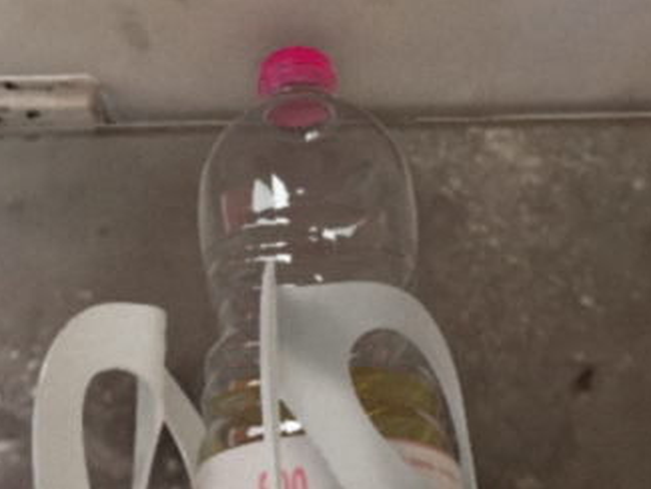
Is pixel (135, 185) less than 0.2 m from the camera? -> No
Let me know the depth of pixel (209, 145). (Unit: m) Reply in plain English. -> The depth is 0.367 m.
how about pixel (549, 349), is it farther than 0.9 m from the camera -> No
